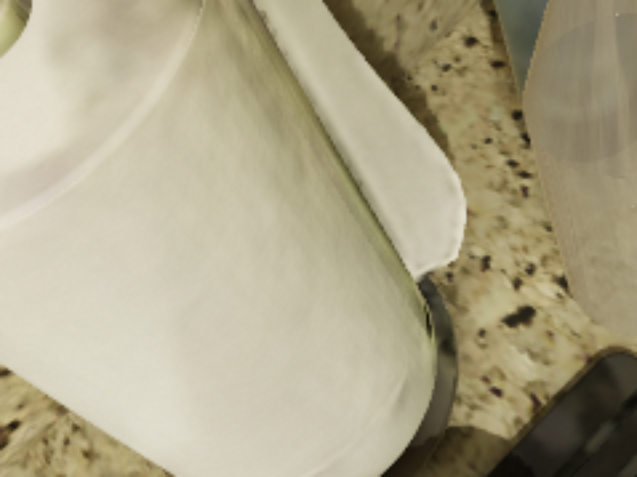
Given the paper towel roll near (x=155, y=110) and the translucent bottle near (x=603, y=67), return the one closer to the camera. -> Closer: the paper towel roll
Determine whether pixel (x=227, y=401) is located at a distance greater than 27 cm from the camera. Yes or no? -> yes
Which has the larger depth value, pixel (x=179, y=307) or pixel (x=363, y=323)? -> Pixel (x=363, y=323), by depth.
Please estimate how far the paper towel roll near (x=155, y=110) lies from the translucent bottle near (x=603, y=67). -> roughly 16.3 cm
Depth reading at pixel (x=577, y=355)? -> It's roughly 50.5 cm from the lens.
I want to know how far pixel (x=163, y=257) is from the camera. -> Roughly 29.9 cm from the viewpoint.
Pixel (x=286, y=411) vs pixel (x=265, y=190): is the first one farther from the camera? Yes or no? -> yes
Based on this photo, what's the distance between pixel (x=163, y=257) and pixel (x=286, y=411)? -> Around 12.4 cm, point to point.
